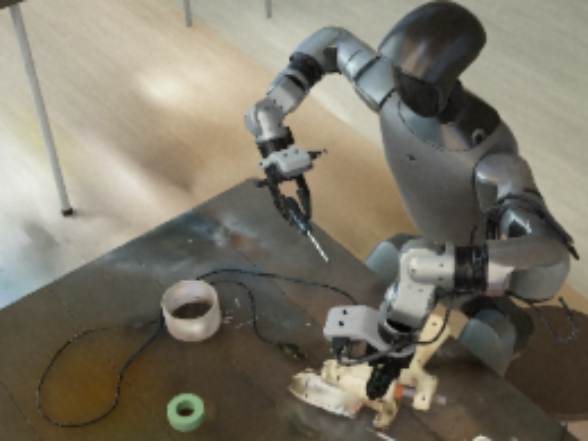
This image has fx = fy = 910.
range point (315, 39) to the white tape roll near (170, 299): 0.5 metres
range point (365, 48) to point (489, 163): 0.3 metres
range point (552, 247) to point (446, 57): 0.3 metres
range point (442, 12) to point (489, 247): 0.3 metres
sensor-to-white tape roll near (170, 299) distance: 1.4 metres
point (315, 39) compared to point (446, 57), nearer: point (446, 57)
